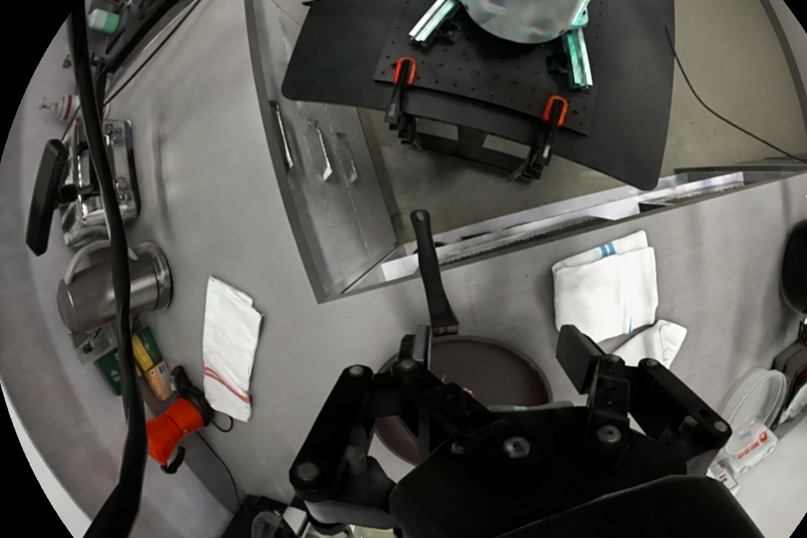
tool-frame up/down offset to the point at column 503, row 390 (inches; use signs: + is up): -9.9
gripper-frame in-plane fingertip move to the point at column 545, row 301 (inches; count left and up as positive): -5.7, -3.5
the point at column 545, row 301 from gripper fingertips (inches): 13.1
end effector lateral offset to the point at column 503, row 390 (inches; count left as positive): -3.5
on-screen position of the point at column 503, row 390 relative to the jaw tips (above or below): below
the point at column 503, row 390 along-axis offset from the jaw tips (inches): 11.1
